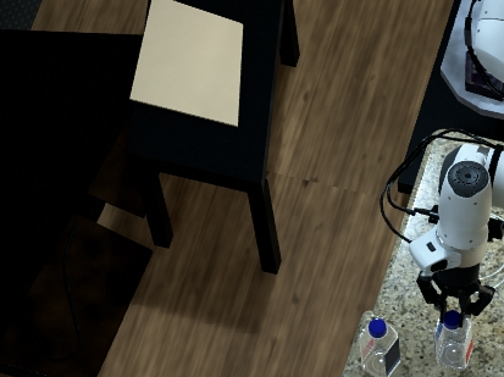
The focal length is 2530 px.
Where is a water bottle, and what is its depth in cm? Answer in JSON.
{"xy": [378, 362], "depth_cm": 455.3}
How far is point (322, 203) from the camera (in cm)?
584.7
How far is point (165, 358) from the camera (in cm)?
569.9
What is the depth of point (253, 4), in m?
5.553
